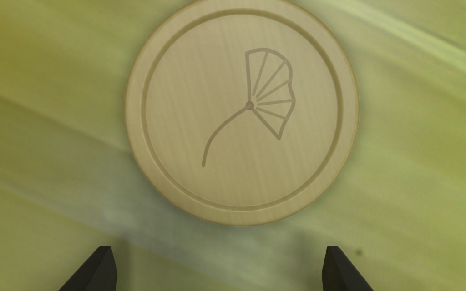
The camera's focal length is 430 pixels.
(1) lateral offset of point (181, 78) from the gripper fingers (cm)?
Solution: left 1.2cm
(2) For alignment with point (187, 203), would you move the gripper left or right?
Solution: left
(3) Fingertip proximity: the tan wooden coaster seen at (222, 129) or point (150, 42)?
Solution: the tan wooden coaster
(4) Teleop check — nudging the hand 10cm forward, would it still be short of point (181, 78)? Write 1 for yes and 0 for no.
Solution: 0
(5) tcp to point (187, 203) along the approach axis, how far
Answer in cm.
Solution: 2.1cm
